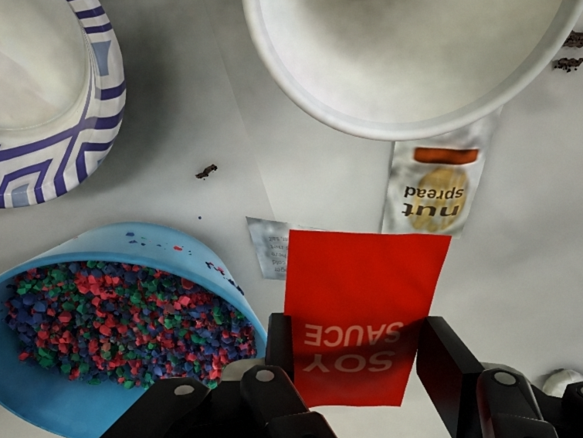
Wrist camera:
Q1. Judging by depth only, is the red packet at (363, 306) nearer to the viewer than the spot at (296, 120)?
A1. Yes

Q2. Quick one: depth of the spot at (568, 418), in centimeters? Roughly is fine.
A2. Approx. 12 centimeters

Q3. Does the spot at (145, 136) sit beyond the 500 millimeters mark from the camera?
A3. No

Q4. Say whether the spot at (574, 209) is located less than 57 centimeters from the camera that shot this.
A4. Yes

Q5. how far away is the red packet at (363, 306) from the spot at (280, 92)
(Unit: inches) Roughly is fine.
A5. Approx. 6 inches

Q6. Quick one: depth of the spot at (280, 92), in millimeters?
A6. Approx. 261 millimeters

